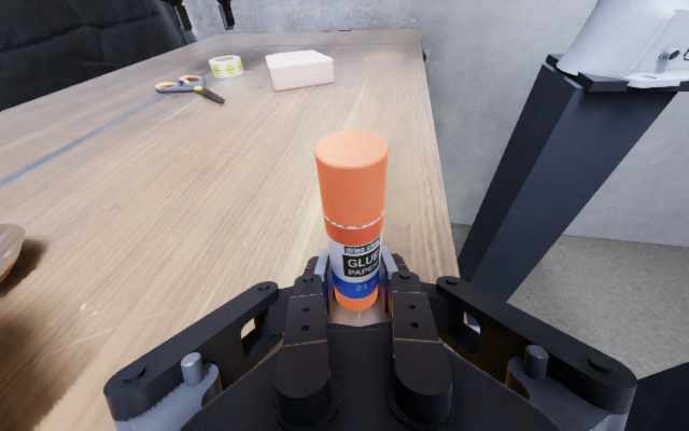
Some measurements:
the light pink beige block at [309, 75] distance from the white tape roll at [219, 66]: 21.3 centimeters
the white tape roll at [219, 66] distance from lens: 51.5 centimeters
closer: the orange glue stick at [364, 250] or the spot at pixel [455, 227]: the orange glue stick at [364, 250]
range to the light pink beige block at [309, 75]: 44.7 centimeters
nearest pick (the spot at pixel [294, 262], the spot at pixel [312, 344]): the spot at pixel [312, 344]
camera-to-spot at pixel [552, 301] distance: 104.5 centimeters
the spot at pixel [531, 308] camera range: 102.7 centimeters
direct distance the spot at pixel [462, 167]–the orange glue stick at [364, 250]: 118.4 centimeters
